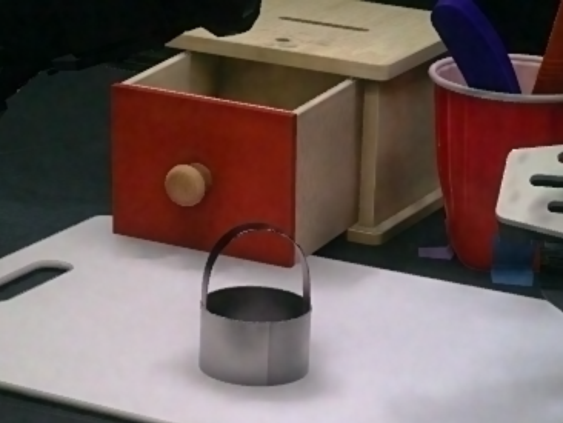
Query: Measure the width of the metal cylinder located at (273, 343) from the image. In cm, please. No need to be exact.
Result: The metal cylinder located at (273, 343): about 6 centimeters.
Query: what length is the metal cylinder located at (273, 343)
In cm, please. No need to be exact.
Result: 8 centimeters, roughly.
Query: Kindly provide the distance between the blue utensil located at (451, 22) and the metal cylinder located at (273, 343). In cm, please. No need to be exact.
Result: It comes to 25 centimeters.
